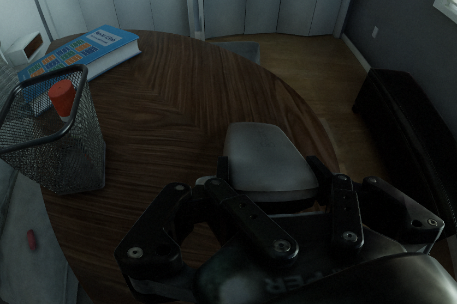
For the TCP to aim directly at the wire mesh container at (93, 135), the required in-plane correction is 163 mm left and 11 mm up.
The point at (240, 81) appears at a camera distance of 358 mm.
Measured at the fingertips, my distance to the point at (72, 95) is 182 mm.
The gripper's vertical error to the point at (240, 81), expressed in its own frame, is 47 mm up.
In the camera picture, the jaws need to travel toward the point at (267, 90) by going up.
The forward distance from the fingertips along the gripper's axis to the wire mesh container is 40 mm.
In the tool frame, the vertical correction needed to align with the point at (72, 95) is 54 mm up.
